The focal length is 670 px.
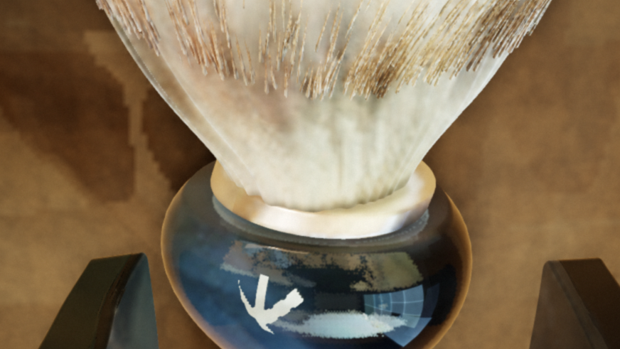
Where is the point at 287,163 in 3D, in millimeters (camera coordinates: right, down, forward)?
(-2, -1, 68)

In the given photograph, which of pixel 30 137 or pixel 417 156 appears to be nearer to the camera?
pixel 417 156

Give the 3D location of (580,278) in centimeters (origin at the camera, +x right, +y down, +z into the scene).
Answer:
(3.1, 1.2, 7.7)

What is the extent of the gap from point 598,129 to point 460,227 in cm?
3.6

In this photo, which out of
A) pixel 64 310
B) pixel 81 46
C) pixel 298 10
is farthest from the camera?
pixel 81 46

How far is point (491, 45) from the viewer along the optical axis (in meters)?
0.069

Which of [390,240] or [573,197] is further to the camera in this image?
[573,197]

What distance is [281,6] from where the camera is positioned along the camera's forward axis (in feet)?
0.166

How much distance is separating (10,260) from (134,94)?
39 mm

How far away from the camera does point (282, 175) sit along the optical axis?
0.071 meters

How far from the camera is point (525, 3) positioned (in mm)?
66

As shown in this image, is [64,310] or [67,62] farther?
[67,62]

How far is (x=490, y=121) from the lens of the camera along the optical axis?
0.345 feet

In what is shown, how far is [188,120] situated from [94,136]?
0.044 metres

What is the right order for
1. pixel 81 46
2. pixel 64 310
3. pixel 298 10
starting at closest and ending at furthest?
1. pixel 298 10
2. pixel 64 310
3. pixel 81 46

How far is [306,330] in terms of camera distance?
78 mm

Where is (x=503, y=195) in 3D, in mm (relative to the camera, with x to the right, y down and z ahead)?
(32, 4, 111)

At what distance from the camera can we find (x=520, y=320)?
123mm

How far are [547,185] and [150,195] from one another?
0.214 feet

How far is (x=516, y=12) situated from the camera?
6.8 cm

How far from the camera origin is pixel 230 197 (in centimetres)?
8.1

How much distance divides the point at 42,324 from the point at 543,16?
3.94 inches

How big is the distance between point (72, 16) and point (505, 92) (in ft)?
0.214
